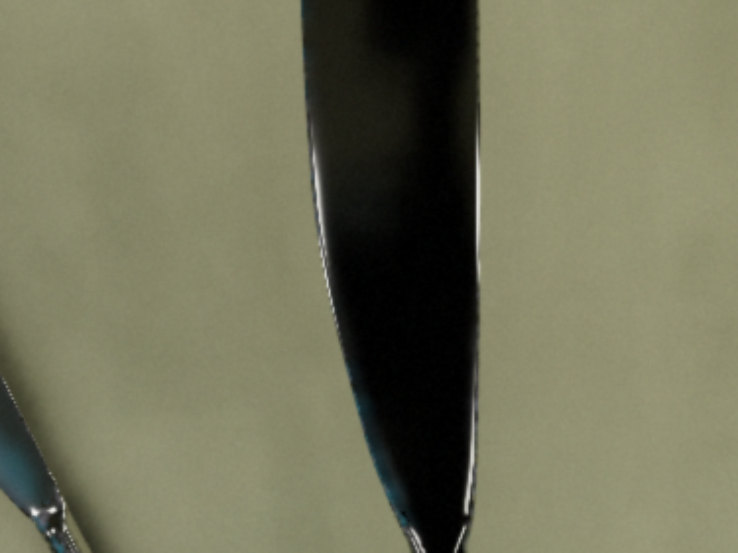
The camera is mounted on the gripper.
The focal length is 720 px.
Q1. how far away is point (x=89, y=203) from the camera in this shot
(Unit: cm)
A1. It's about 15.8 cm away.

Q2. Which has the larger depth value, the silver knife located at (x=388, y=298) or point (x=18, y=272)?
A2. Point (x=18, y=272) is further away.

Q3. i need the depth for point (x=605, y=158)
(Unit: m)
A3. That's 0.146 m.

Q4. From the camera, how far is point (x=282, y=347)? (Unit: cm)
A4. Approximately 16.6 cm.

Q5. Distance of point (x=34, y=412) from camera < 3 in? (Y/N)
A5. N

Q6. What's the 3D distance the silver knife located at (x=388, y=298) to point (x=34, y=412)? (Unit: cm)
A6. roughly 12.5 cm

